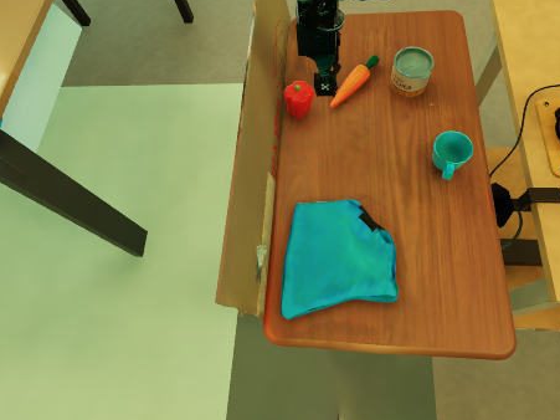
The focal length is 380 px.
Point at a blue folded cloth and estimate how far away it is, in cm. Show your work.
Position in the image: (337, 239)
Edge pixels: (284, 261), (395, 252)
Span in the image = sqrt((395 - 284)^2 + (261 - 252)^2) = 111 px
Physical span: about 16.0 cm
Distance = focal length * physical span / span in the image = 380 * 16.0 / 111 = 54.8 cm
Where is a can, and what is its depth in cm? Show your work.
Position in the image: (412, 86)
Edge pixels: (390, 79), (424, 89)
Span in the image = sqrt((424 - 390)^2 + (89 - 79)^2) = 35 px
Physical span: about 5.9 cm
Distance = focal length * physical span / span in the image = 380 * 5.9 / 35 = 64.1 cm
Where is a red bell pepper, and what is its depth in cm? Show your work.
Position in the image: (297, 102)
Edge pixels: (299, 80), (299, 117)
Span in the image = 117 - 80 = 37 px
Physical span: about 6.1 cm
Distance = focal length * physical span / span in the image = 380 * 6.1 / 37 = 62.6 cm
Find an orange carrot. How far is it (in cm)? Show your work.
Position in the image: (348, 88)
Edge pixels: (330, 104), (377, 57)
Span in the image = sqrt((377 - 330)^2 + (104 - 57)^2) = 66 px
Physical span: about 11.9 cm
Distance = focal length * physical span / span in the image = 380 * 11.9 / 66 = 68.5 cm
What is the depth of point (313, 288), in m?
0.526
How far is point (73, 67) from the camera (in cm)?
172.1
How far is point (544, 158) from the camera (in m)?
0.592
